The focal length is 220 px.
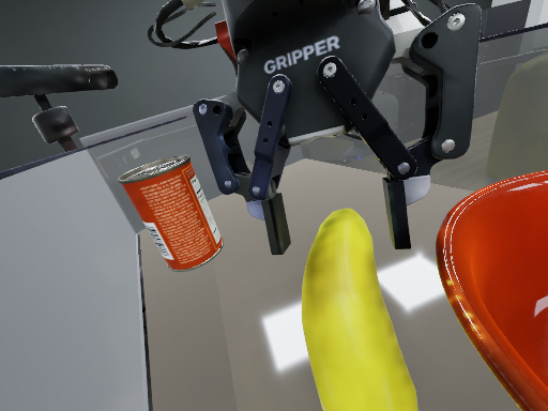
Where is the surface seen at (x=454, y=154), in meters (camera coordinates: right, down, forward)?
(0.079, -0.022, 0.099)

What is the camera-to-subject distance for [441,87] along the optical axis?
0.313ft

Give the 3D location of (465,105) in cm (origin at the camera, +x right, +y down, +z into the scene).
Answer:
(8.0, -4.2, 9.3)

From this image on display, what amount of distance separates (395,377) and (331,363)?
0.063 feet

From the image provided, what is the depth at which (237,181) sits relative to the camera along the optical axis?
13.9 centimetres

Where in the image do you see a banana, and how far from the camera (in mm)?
(343, 351), 76 mm

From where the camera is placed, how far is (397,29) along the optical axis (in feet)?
1.64

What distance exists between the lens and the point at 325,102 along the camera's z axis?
0.11m

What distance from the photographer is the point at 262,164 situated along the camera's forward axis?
0.425 ft

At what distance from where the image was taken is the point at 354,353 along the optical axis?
0.07 m

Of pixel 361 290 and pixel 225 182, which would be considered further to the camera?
pixel 225 182

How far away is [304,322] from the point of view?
0.09m

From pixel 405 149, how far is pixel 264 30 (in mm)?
87

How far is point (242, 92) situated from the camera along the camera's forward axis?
12.5 cm

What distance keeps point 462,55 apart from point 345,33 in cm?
4.9

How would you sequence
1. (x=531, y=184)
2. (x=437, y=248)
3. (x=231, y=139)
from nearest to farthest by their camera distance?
(x=437, y=248) < (x=531, y=184) < (x=231, y=139)

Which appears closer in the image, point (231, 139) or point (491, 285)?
point (491, 285)

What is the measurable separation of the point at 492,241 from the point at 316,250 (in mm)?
78

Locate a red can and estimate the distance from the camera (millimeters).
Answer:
(181, 242), 176 millimeters
